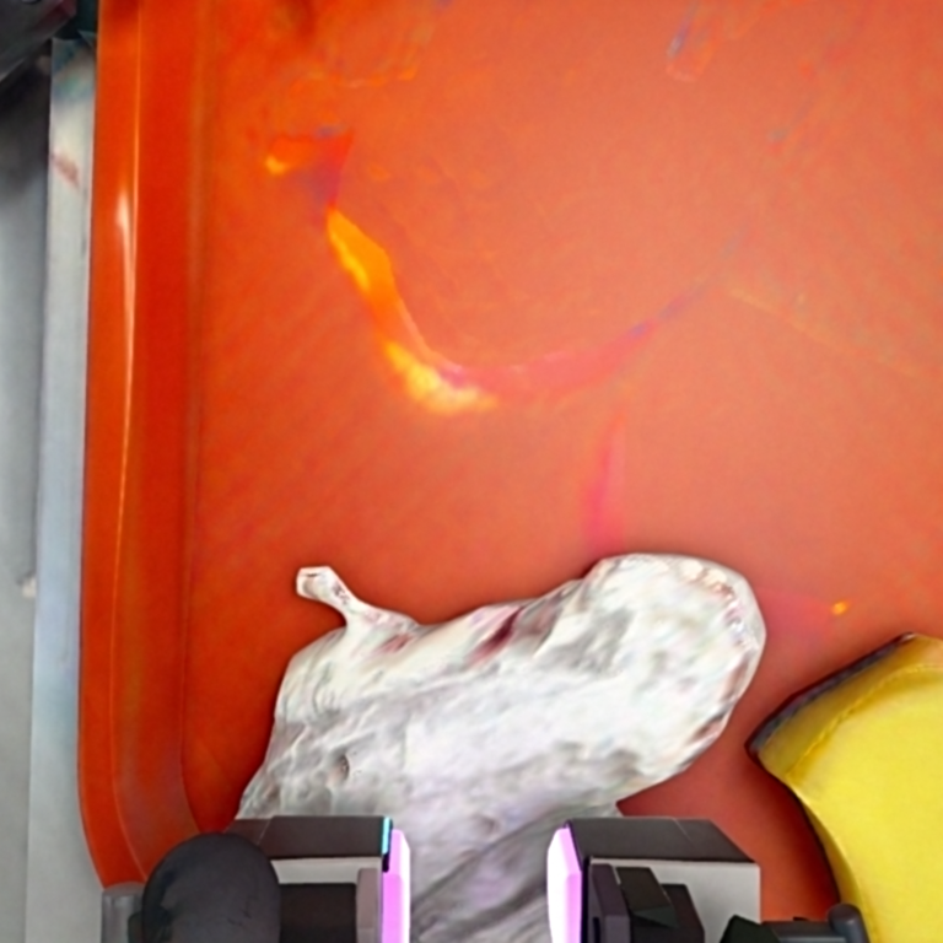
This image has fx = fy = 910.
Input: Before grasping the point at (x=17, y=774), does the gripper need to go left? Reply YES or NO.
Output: YES
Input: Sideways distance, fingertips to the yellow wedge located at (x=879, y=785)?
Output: 80mm right
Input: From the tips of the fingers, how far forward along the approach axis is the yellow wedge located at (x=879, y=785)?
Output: Approx. 7mm
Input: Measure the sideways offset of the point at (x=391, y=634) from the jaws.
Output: 18mm left
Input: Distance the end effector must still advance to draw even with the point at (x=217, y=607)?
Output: Approx. 31mm
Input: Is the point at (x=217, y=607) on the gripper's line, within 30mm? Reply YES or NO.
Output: NO
